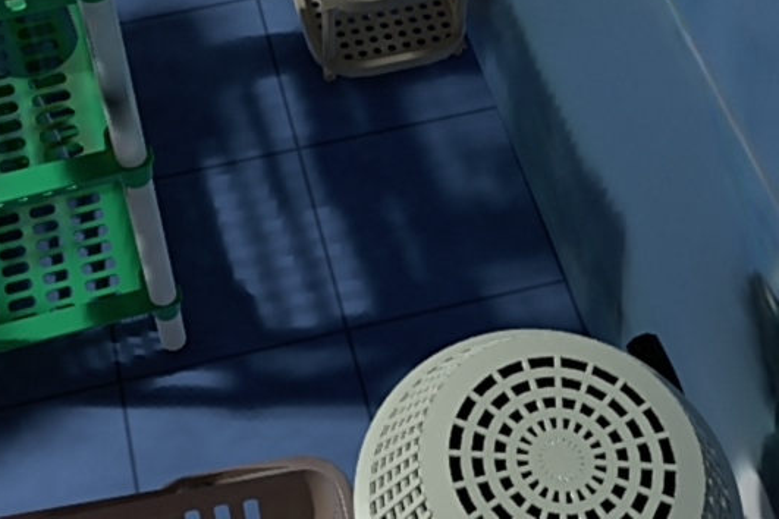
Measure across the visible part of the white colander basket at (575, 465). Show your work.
Actual size ≈ 18.1 cm
Edges: (371, 424), (708, 424)
Size in pixels = 708 - 371 = 337 px
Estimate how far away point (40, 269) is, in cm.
120.2
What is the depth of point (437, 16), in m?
1.361
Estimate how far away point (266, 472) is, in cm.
94.3
